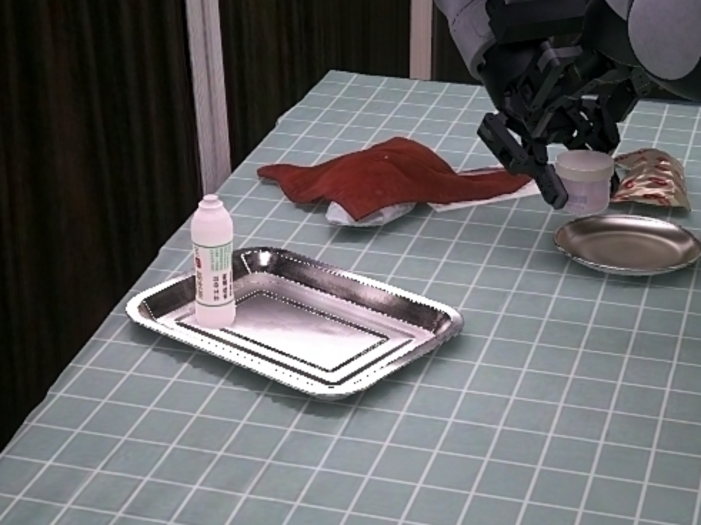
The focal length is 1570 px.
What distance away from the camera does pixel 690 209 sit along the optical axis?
5.087ft

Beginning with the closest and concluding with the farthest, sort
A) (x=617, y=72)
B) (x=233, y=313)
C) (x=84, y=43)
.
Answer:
(x=617, y=72), (x=233, y=313), (x=84, y=43)

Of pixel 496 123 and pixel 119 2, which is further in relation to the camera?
pixel 119 2

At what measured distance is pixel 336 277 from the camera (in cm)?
139.4

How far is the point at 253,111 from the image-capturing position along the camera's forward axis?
6.803 feet

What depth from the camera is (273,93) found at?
210.1 centimetres

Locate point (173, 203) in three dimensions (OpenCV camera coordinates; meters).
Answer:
(-0.225, -0.075, 1.992)

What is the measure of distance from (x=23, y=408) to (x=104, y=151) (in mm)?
351

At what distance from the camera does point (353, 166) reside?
5.158 feet

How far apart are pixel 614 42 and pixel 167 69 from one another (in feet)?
2.779

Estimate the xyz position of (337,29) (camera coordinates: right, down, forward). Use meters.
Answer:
(-0.018, -0.326, 2.189)

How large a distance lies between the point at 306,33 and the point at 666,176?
69.8cm

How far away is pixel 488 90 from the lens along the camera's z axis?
147.6 centimetres

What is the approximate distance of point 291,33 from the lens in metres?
2.105

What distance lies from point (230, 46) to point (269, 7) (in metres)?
0.089

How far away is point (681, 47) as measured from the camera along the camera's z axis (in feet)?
3.326

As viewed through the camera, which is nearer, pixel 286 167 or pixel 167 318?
pixel 167 318
